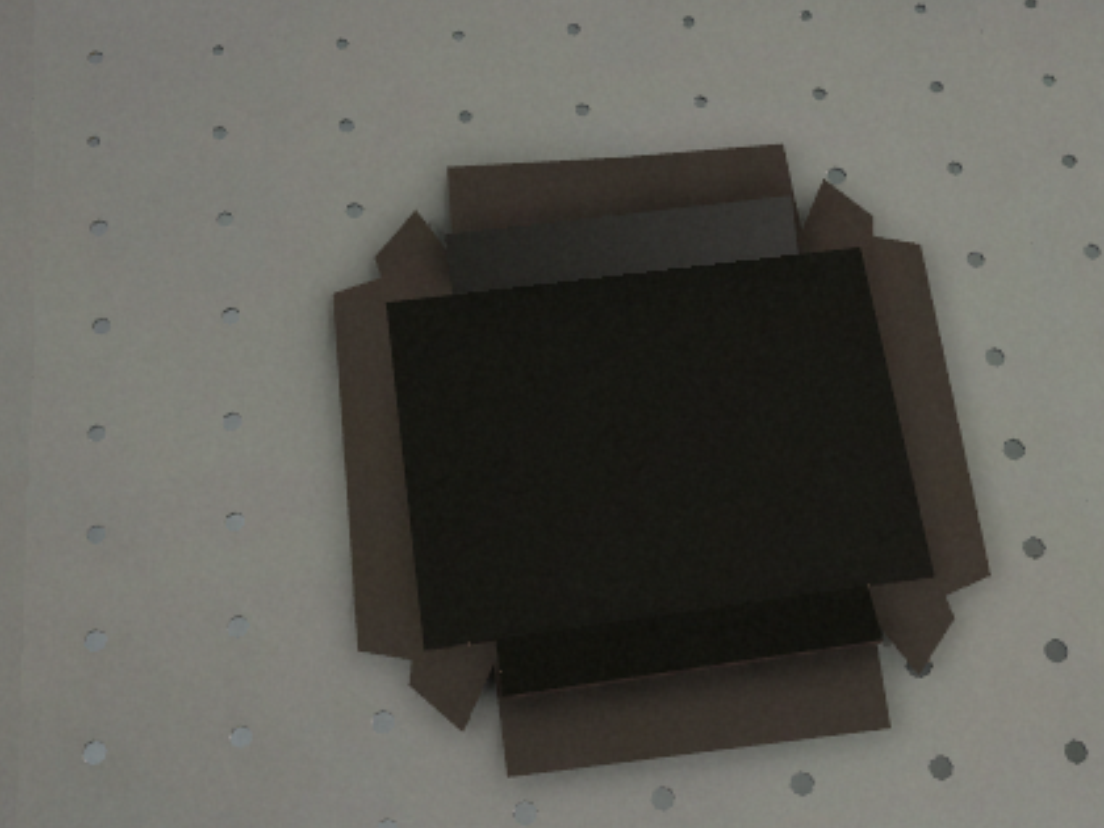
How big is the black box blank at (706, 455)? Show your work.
Real size ≈ 14.8 cm
Opposite edges: (347, 481), (961, 437)
Size in the image = √((961 − 347)² + (481 − 437)²) = 616 px
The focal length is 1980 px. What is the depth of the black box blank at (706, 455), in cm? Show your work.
Depth = focal length × real size ÷ size in the image = 1980 × 14.8 ÷ 616 = 47.6 cm
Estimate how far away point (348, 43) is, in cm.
52.0
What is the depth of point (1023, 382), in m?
0.49
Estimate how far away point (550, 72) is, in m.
0.52
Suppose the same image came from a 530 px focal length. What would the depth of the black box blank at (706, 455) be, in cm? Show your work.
Depth = focal length × real size ÷ size in the image = 530 × 14.8 ÷ 616 = 12.7 cm
